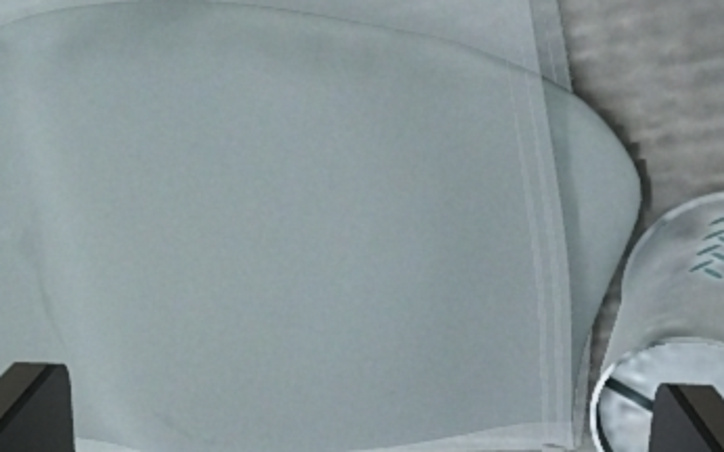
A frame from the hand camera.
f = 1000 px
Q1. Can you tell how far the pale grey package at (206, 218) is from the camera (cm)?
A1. 31.5 centimetres

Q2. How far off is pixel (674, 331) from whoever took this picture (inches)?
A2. 9.3 inches

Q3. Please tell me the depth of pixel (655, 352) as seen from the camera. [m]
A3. 0.243 metres

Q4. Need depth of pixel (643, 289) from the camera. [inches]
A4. 10.5 inches

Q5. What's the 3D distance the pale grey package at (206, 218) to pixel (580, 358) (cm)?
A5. 12.6 centimetres

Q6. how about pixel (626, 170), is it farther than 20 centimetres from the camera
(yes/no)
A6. yes

